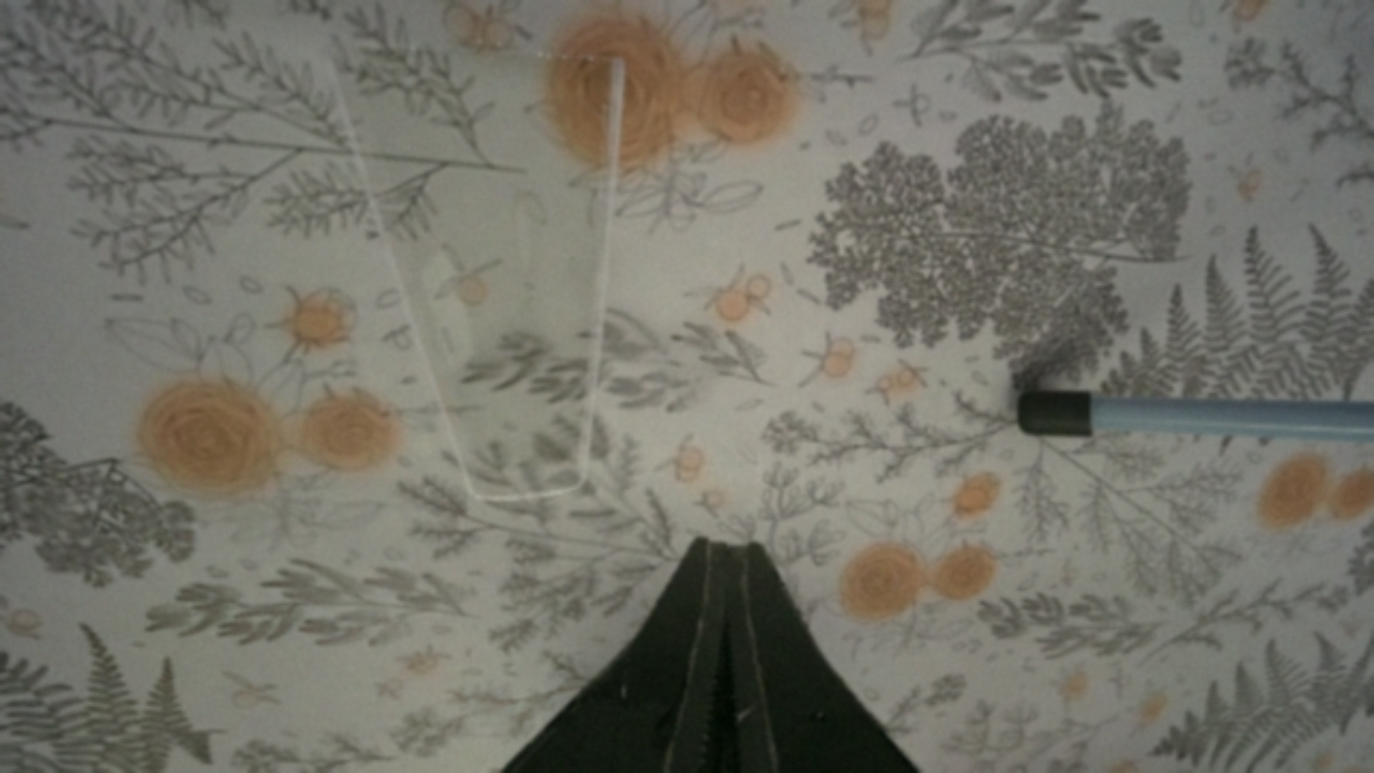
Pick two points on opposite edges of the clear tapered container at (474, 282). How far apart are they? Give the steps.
Actual size ≈ 13.7 cm
Edge pixels: (474, 41), (474, 496)
Size in pixels = 496 - 41 = 455 px
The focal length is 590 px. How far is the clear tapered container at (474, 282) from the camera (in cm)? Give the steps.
Depth = focal length * actual size / size in pixels = 590 * 13.7 / 455 = 17.8 cm
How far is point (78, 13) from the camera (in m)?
0.155
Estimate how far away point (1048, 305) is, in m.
0.231
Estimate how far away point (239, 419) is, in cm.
19.1
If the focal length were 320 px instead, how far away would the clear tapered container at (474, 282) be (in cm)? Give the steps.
Depth = focal length * actual size / size in pixels = 320 * 13.7 / 455 = 9.6 cm
